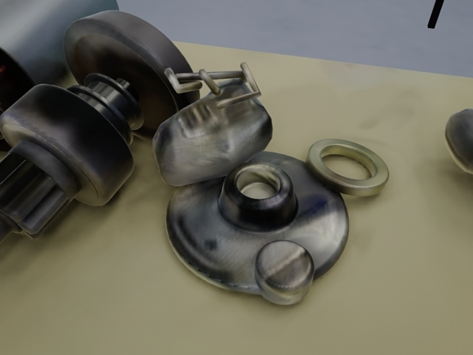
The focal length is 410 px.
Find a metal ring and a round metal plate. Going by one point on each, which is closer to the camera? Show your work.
Metal ring: at (337, 181), depth ≈ 16.5 cm
Round metal plate: at (278, 241), depth ≈ 14.2 cm
Compare the depths: 14.2 < 16.5
Closer: round metal plate
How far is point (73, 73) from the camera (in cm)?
18.5
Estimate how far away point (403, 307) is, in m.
0.138
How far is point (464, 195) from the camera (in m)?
0.175
